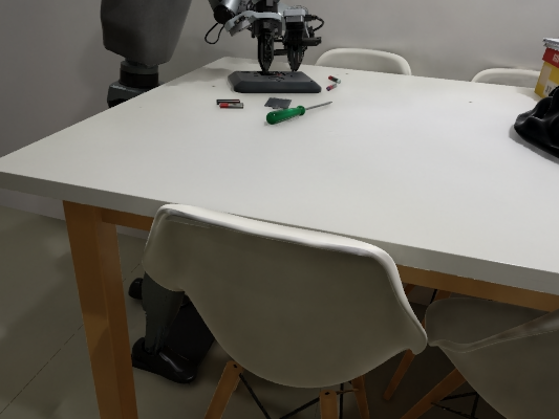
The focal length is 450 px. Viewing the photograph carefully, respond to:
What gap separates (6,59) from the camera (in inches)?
63.01

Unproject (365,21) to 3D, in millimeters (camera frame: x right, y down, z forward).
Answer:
(234, -514, 1248)

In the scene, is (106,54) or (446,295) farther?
(106,54)

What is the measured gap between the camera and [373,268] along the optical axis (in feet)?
1.552

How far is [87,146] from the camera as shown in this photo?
2.019ft

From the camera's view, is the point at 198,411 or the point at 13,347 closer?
the point at 198,411

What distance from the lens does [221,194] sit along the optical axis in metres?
0.513

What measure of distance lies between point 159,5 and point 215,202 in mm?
579

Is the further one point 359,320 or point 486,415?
point 486,415

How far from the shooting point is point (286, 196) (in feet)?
1.707

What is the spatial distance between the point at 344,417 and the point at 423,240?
0.861m

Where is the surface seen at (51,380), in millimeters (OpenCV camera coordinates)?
(-605, 456, 1175)

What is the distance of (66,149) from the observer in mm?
600

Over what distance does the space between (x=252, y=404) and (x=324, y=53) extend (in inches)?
38.14

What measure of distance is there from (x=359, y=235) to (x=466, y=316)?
1.708 ft

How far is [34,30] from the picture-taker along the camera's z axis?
4.983 feet

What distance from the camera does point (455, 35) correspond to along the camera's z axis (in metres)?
1.209
